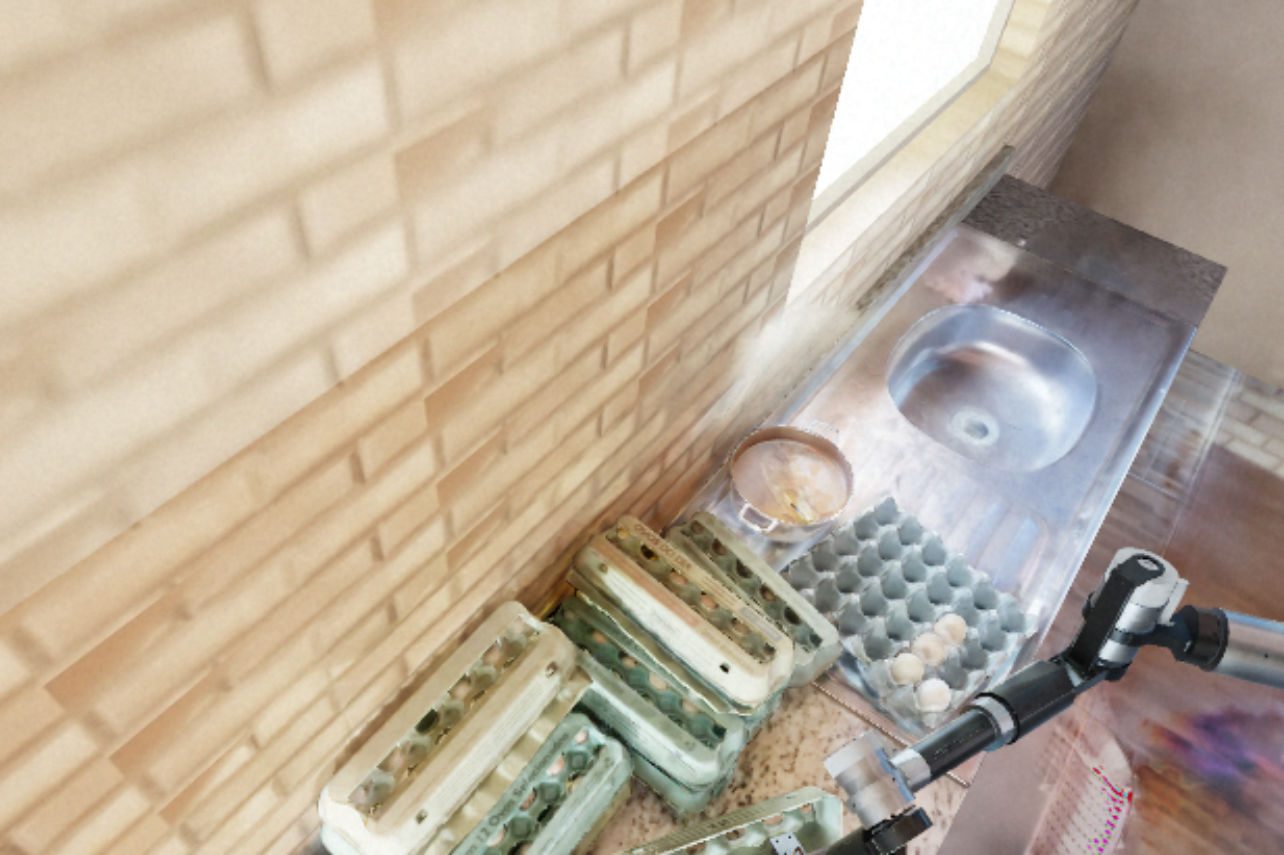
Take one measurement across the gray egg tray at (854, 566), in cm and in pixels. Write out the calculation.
Real size: about 30.4 cm
Edges: (838, 528), (988, 678)
Size in the image = sqrt((988 - 838)^2 + (678 - 528)^2) = 212 px
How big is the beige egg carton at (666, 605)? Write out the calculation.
Real size: about 29.1 cm
Edges: (586, 541), (775, 692)
Size in the image = sqrt((775 - 586)^2 + (692 - 541)^2) = 242 px
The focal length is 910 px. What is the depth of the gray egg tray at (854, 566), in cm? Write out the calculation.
Distance from the camera = focal length * real size / size in the image = 910 * 30.4 / 212 = 130.5 cm
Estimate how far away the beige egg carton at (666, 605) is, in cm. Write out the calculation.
Distance from the camera = focal length * real size / size in the image = 910 * 29.1 / 242 = 109.4 cm
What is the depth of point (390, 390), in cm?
67.6
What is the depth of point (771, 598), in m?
1.293
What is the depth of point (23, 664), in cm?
52.2
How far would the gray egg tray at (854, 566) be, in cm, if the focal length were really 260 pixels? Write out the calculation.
Distance from the camera = focal length * real size / size in the image = 260 * 30.4 / 212 = 37.3 cm
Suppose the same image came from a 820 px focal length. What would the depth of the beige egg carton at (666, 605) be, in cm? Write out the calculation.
Distance from the camera = focal length * real size / size in the image = 820 * 29.1 / 242 = 98.6 cm
